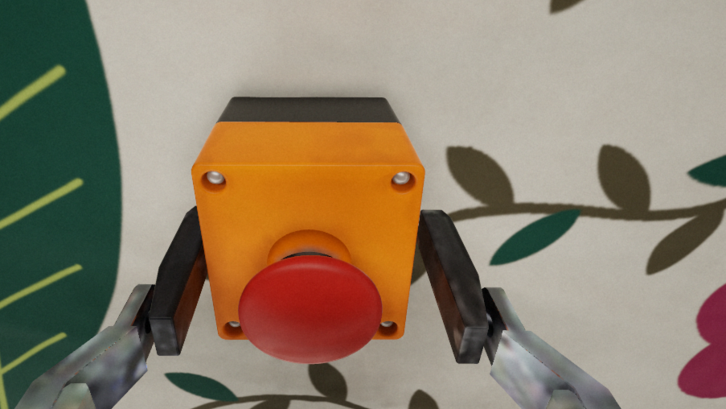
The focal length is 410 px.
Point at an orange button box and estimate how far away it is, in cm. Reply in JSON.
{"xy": [272, 237], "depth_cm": 13.5}
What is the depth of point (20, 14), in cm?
16.3
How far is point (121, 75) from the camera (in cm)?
17.3
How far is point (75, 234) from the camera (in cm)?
21.1
